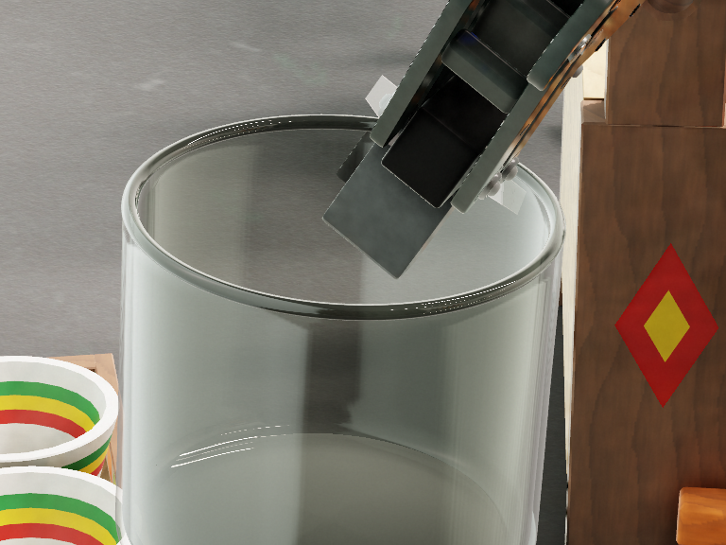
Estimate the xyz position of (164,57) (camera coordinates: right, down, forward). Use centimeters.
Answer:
(-4.9, -5.3, 87.3)

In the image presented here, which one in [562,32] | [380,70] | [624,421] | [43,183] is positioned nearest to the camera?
[562,32]

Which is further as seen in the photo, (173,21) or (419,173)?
(173,21)

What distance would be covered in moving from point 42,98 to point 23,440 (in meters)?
0.216

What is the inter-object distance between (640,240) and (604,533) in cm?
5.8

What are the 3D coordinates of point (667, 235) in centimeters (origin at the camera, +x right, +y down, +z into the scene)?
(5.2, -0.6, 59.9)

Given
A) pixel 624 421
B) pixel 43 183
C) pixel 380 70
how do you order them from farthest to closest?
pixel 380 70, pixel 43 183, pixel 624 421

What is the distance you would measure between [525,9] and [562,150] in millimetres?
244

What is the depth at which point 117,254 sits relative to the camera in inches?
30.34

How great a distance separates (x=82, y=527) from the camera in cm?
60.5

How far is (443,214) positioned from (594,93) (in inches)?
3.34

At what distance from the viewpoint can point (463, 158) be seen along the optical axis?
1.653 feet

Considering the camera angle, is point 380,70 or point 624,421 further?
point 380,70

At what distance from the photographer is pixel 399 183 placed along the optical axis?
52.5cm

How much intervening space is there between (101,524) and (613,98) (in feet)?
0.373

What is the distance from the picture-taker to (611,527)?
2.050ft

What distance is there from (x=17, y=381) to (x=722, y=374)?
5.13 inches

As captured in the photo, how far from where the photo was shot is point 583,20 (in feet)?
1.526

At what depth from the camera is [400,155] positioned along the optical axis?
1.667ft

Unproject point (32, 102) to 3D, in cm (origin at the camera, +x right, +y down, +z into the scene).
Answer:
(-8.0, -4.1, 84.6)

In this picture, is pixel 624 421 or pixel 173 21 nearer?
pixel 624 421

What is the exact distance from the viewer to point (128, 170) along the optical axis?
2.661 ft

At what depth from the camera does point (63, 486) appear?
605mm
